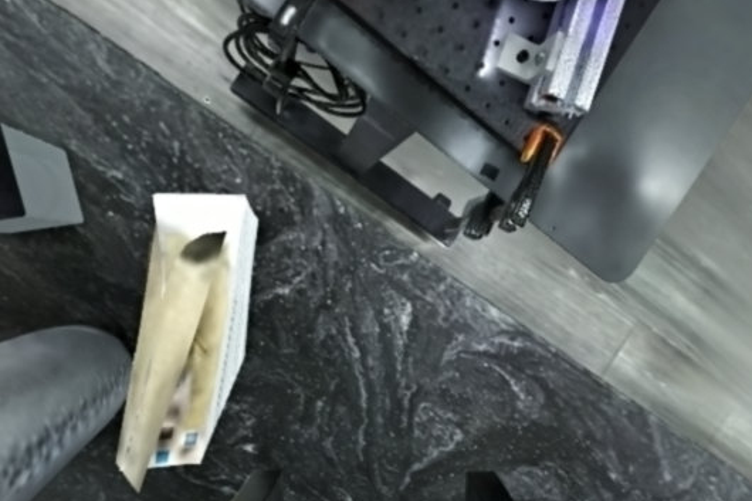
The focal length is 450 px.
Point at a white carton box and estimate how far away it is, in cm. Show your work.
Pixel: (178, 314)
Opposite edges: (172, 465), (210, 194)
Span in the image = √((210 - 172)² + (465 - 194)²) = 274 px
Physical span ≈ 9.4 cm
Distance = focal length × physical span / span in the image = 450 × 9.4 / 274 = 15.4 cm
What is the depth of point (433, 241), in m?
1.22
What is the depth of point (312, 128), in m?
1.04
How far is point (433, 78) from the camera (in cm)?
42.2
